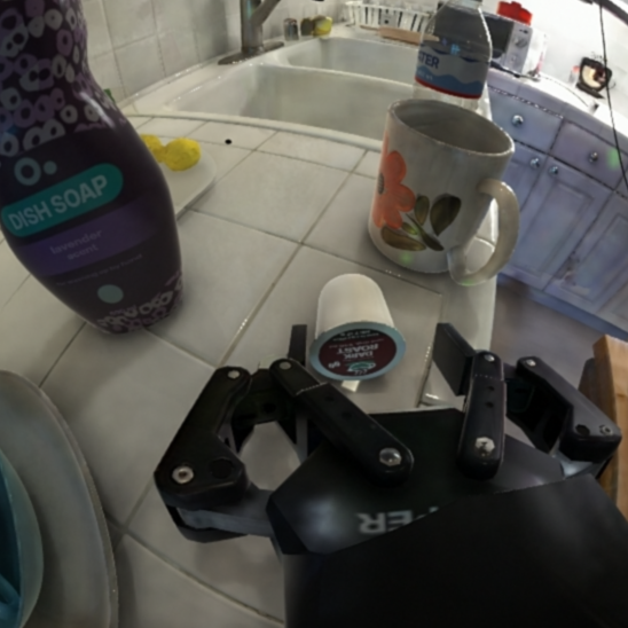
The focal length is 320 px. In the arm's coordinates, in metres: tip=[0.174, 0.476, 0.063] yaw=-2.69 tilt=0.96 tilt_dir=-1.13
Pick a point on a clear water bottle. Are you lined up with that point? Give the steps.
Clear water bottle: pixel (456, 36)
Going straight down, the gripper lands at: (363, 352)
Error right in the image ≈ 0.077 m
Error up in the image ≈ 0.177 m
Image right, in the arm's axes = (cos(yaw), sin(yaw)) = (cos(-2.69), sin(-2.69)) = (-0.900, -0.436)
Image up, in the arm's axes = (-sin(yaw), cos(yaw)) = (0.436, -0.900)
Move = error right × image right + error up × image up = 0.077 × (-0.900, -0.436) + 0.177 × (0.436, -0.900) = (0.008, -0.193) m
Goal = tip + move = (0.174, 0.476) + (0.008, -0.193) = (0.182, 0.283) m
Length of the move = √(0.008² + (-0.193)²) = 0.193 m
Lined up (within 0.02 m)? 0.193 ≥ 0.02, so no
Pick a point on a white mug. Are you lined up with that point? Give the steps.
White mug: pixel (429, 216)
Going straight down, the gripper lands at: (363, 352)
Error right in the image ≈ 0.040 m
Error up in the image ≈ 0.065 m
Image right, in the arm's axes = (cos(yaw), sin(yaw)) = (cos(-2.69), sin(-2.69)) = (-0.900, -0.436)
Image up, in the arm's axes = (-sin(yaw), cos(yaw)) = (0.436, -0.900)
Move = error right × image right + error up × image up = 0.040 × (-0.900, -0.436) + 0.065 × (0.436, -0.900) = (-0.008, -0.076) m
Goal = tip + move = (0.174, 0.476) + (-0.008, -0.076) = (0.166, 0.400) m
Length of the move = √((-0.008)² + (-0.076)²) = 0.076 m
Lined up (within 0.02 m)? 0.076 ≥ 0.02, so no
